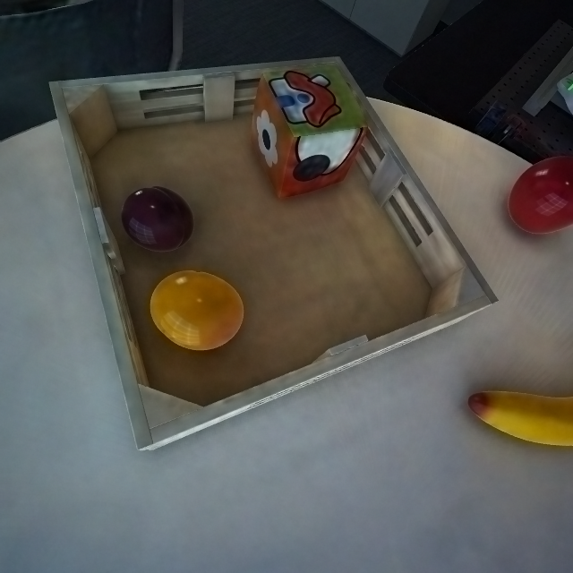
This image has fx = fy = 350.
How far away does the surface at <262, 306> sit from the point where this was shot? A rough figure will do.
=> 29 centimetres
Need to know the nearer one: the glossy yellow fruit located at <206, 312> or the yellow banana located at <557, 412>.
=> The glossy yellow fruit
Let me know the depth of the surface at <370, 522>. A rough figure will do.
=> 25 centimetres
